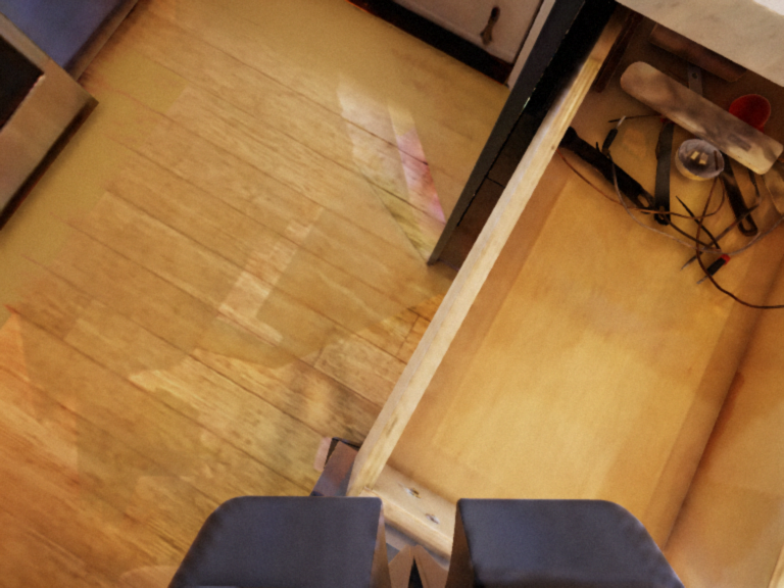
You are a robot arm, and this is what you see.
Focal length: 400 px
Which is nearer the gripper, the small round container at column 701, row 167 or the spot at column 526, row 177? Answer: The nearer one: the spot at column 526, row 177.
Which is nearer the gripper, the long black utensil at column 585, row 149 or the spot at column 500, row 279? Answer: The nearer one: the spot at column 500, row 279.
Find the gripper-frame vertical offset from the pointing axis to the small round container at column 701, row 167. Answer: Move 12.9 cm up.
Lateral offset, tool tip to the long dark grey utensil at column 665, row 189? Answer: About 24.1 cm to the right.
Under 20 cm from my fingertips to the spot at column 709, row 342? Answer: No.
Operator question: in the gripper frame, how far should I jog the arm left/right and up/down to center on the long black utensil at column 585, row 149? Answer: Move 16.4 cm to the right and 14.6 cm up.
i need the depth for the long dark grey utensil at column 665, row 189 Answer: I'd estimate 37.5 cm.
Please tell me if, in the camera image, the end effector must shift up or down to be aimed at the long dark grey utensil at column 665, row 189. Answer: I'd say up.
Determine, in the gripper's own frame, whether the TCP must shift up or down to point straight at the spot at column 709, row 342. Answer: For pointing at the spot at column 709, row 342, the required vertical shift in the end effector's frame is down.
